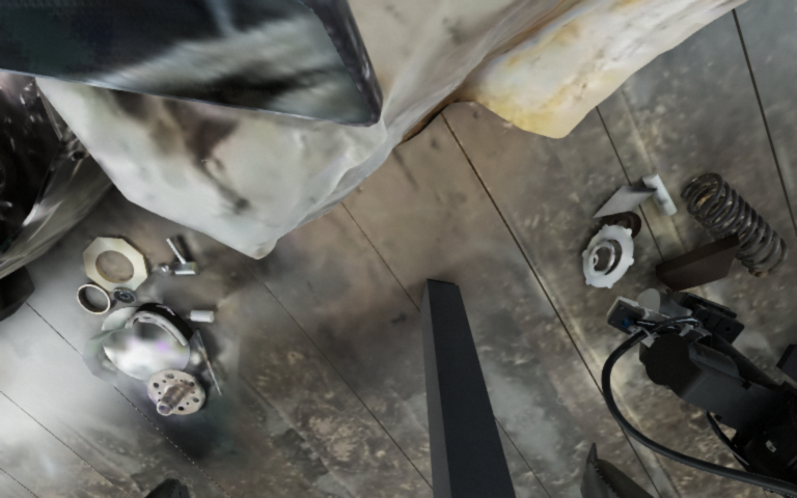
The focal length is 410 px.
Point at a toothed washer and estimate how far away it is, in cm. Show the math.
Location: (603, 279)
Edge pixels: (583, 257), (632, 254)
Span in the image = √((632 - 583)² + (257 - 254)²) = 49 px
Actual span ≈ 7.0 cm
Depth = focal length · actual span / span in the image = 410 · 7.0 / 49 = 58.6 cm
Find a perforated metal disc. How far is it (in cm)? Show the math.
Location: (174, 387)
Edge pixels: (148, 393), (204, 390)
Span in the image = √((204 - 148)² + (393 - 390)²) = 56 px
Actual span ≈ 10.1 cm
Depth = focal length · actual span / span in the image = 410 · 10.1 / 56 = 73.9 cm
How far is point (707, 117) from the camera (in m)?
0.567
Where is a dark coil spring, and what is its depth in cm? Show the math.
Location: (694, 213)
Edge pixels: (691, 181), (779, 269)
Span in the image = √((779 - 691)² + (269 - 181)²) = 124 px
Actual span ≈ 17.4 cm
Depth = focal length · actual span / span in the image = 410 · 17.4 / 124 = 57.5 cm
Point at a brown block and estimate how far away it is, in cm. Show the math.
Location: (685, 275)
Edge pixels: (694, 249), (708, 283)
Span in the image = √((708 - 694)² + (283 - 249)²) = 37 px
Actual span ≈ 5.4 cm
Depth = focal length · actual span / span in the image = 410 · 5.4 / 37 = 59.8 cm
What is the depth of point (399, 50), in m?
0.155
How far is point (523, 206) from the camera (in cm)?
61.5
